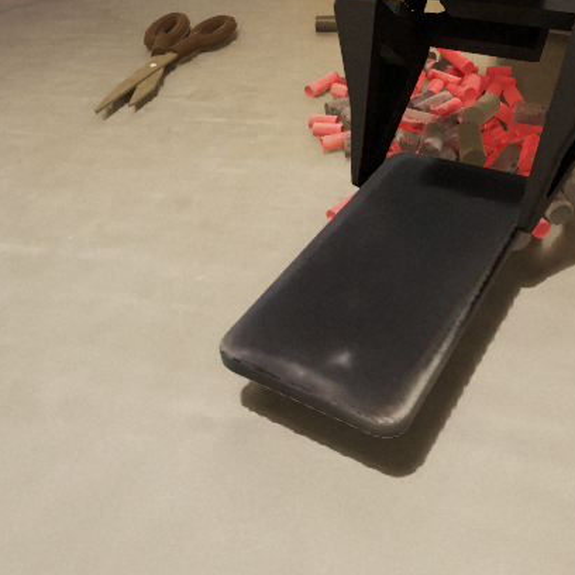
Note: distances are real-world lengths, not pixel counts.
distance from point (485,255) to point (330,386) is roughly 8 centimetres
The photo places the black smartphone @ (302,334) at a depth of 26 centimetres.
The range from the camera to point (557,17) is 27 centimetres.
